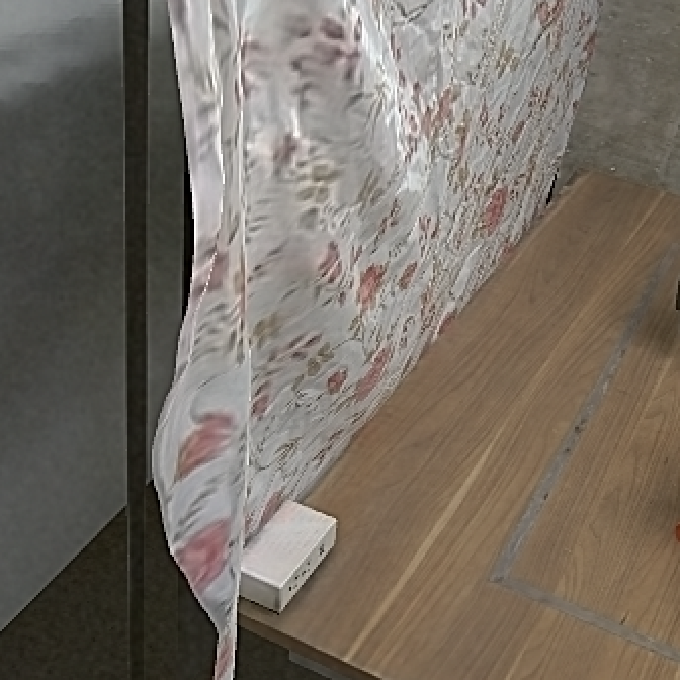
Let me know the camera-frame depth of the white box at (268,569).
4.2 ft.
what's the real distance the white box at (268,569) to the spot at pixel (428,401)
1.6 ft.
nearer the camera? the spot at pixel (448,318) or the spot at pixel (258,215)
The spot at pixel (258,215).
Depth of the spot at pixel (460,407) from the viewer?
5.5 ft.
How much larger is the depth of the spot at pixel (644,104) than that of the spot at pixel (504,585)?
3.1 ft.
